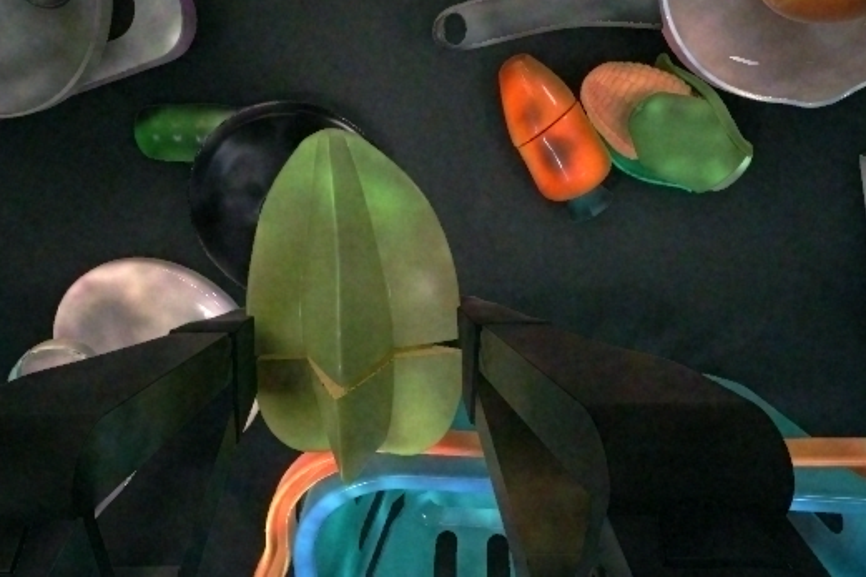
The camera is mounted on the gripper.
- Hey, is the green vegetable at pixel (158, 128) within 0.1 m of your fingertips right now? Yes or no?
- no
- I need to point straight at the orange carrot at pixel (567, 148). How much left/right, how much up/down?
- right: 0.087 m, then up: 0.006 m
